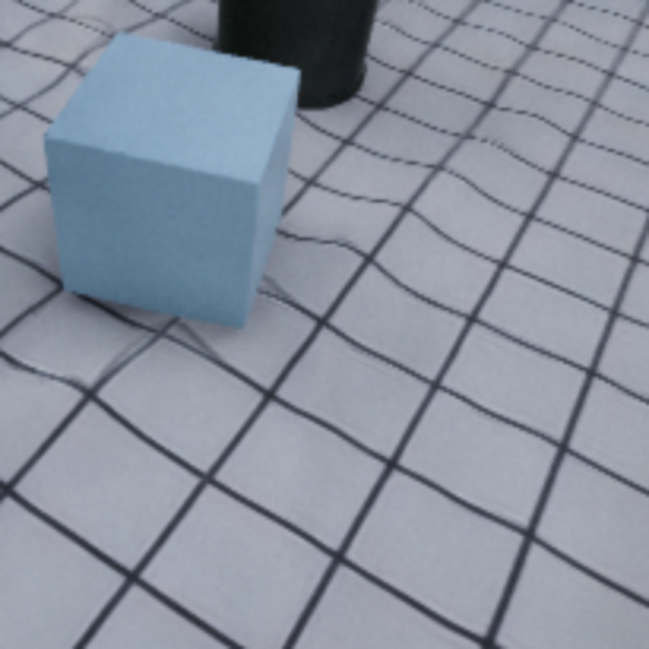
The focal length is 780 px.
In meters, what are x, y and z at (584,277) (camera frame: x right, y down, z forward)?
(0.108, -0.022, 0.337)

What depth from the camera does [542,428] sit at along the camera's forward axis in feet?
0.919

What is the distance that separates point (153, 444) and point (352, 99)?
0.227m

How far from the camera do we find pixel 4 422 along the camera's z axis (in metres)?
0.244

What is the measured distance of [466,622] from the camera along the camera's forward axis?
0.763 feet

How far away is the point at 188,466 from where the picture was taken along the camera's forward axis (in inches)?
9.87

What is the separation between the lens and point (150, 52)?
275 millimetres

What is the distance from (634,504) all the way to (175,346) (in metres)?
0.163

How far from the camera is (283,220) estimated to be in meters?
0.335

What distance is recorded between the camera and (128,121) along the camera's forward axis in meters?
0.245

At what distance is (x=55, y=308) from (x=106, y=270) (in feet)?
0.089

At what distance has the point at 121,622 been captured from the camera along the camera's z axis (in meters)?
0.217

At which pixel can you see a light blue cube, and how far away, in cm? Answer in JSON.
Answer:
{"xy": [121, 159], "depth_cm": 23.7}

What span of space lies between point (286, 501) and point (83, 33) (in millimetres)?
292

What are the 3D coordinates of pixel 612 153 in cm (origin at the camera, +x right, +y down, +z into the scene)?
(14.4, -8.8, 40.2)
